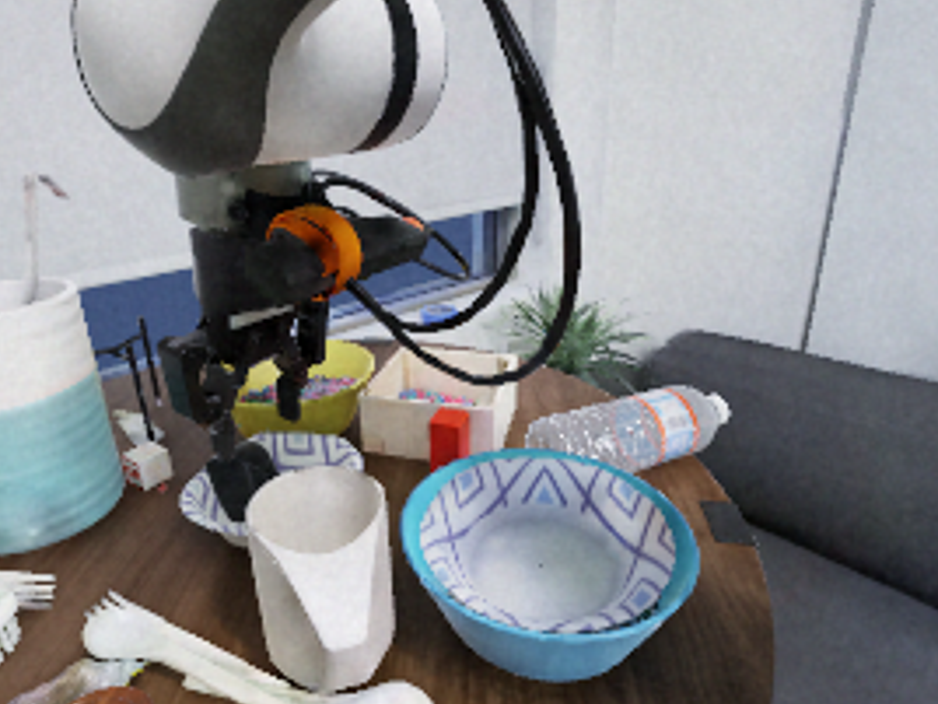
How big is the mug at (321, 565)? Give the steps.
Physical size ≈ 12.3 cm
Edges: (309, 466), (337, 689)
Size in pixels = sqrt((337 - 309)^2 + (689 - 466)^2) = 225 px
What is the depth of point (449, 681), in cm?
34.0
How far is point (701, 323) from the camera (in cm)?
164.4
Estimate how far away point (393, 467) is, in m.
0.554
